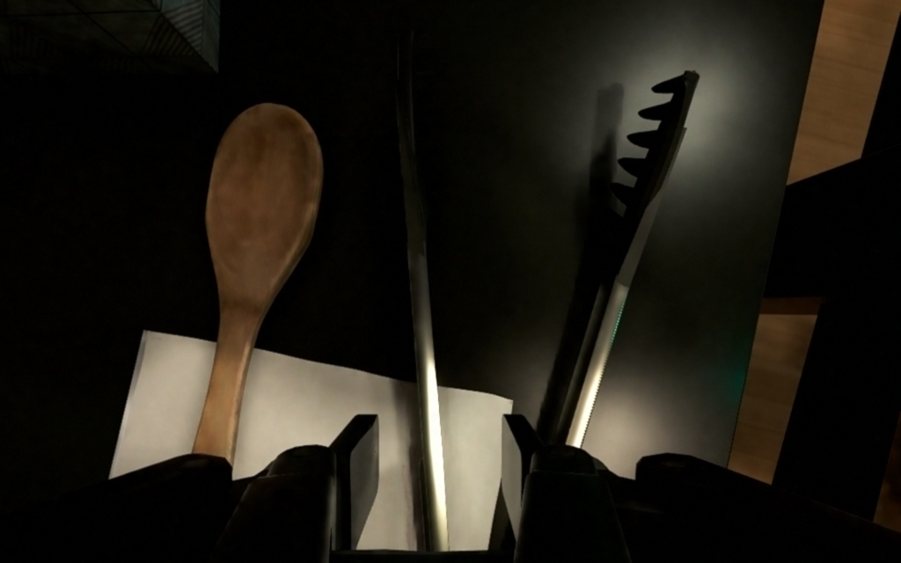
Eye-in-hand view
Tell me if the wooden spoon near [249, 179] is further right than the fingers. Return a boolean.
False

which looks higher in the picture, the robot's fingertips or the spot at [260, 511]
The robot's fingertips are higher in the picture.

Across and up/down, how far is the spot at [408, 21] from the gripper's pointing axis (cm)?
Move the gripper 1.7 centimeters to the left and 17.6 centimeters up.

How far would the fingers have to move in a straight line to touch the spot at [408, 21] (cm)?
Close to 19.0 centimeters.

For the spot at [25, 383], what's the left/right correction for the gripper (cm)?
Looks like 18.6 centimeters to the left.

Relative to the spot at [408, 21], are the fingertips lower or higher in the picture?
In the picture, the fingertips appear lower than the spot at [408, 21].

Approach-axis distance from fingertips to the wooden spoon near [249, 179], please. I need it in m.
0.059 meters along the approach axis.

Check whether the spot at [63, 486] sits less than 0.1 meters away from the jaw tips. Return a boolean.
False

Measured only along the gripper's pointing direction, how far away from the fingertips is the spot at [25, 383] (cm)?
The spot at [25, 383] is 6.7 centimeters ahead.

